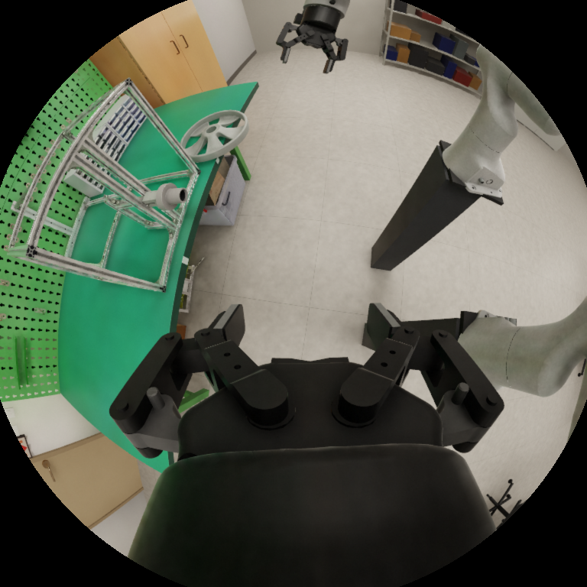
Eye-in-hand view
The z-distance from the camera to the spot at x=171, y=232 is 2 ft.
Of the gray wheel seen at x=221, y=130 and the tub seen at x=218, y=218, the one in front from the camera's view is the gray wheel.
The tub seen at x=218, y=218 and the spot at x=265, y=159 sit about 2 ft from each other.
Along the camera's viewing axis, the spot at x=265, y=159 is 5 ft out.
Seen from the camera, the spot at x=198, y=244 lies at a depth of 5 ft.
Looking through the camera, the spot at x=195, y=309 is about 5 ft away.
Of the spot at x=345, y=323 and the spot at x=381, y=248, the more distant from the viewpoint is the spot at x=345, y=323.
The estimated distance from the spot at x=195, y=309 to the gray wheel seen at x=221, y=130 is 4 ft.
